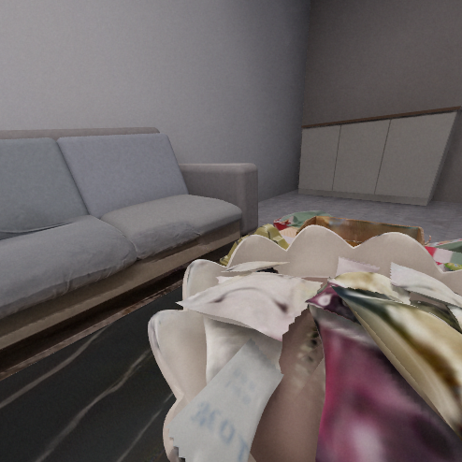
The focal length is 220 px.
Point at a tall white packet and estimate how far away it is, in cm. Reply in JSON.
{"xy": [222, 451], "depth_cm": 5.8}
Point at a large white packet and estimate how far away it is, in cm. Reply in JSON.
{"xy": [253, 306], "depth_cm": 11.2}
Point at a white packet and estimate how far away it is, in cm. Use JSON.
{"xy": [421, 280], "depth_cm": 13.8}
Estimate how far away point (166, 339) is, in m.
0.12
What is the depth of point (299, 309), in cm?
13.0
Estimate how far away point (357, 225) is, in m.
0.58
